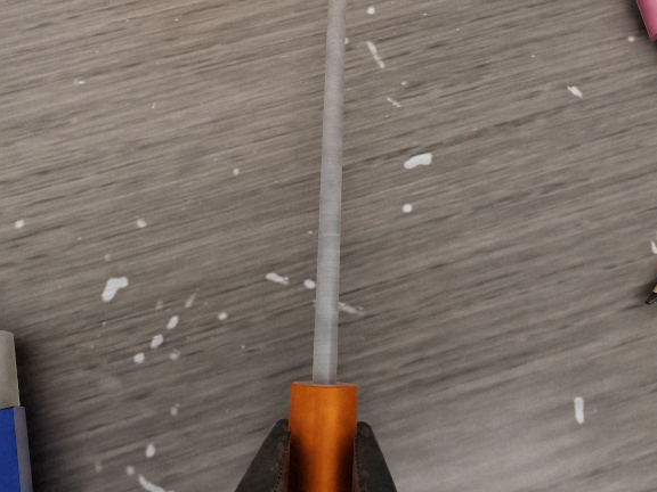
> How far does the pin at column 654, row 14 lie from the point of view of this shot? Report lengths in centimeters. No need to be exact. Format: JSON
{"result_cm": 17}
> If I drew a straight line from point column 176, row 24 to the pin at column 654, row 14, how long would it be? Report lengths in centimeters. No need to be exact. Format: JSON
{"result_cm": 22}
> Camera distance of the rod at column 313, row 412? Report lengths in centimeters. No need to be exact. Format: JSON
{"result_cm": 8}
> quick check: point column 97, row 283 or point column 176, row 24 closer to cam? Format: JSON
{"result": "point column 97, row 283"}
